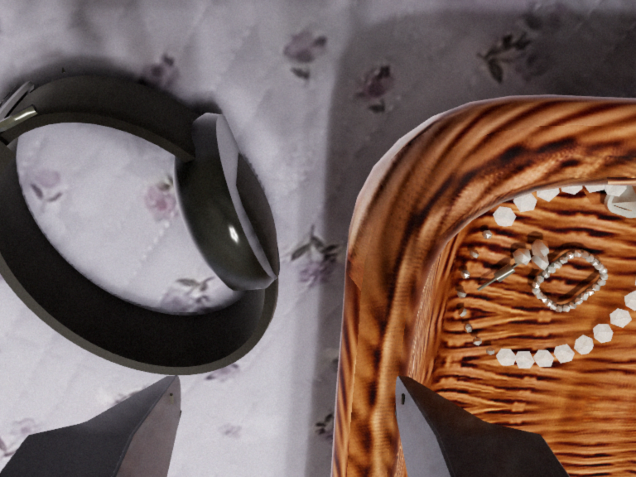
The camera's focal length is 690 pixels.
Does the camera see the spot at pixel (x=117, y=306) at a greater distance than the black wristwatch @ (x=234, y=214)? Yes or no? Yes
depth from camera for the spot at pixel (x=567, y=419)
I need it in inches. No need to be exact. 9 inches
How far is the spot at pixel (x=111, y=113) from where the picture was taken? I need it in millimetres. 144 millimetres
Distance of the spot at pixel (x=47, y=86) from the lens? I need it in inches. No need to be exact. 6 inches
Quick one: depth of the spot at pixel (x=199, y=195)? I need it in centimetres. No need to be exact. 15 centimetres
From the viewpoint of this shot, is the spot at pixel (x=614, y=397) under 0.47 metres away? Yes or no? Yes
